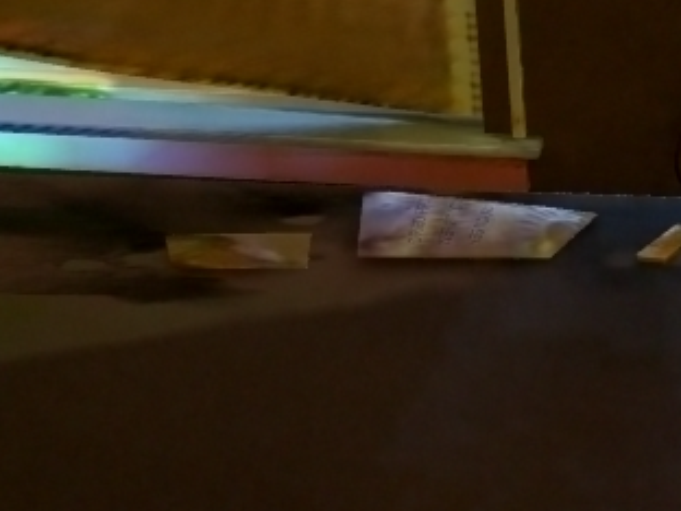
**is point x=649, y=494 further away than 3.3 m from cam**
nope

**What depth does the camera see point x=586, y=223 at? Report lengths in m. Digits only.**
3.13

**How far from point x=295, y=341 is point x=605, y=42? Report lengths in m. Digits only.**
0.97

**Estimate how far from the lens point x=295, y=341 is. Report lengths in m. Digits only.**
2.97

**Determine the distance from point x=481, y=477 to point x=649, y=494. Report lengths in m. Digits only.**
0.18

**Kindly provide the distance between point x=660, y=254 and point x=586, y=223. Report lengths in m. Digits only.**
0.12

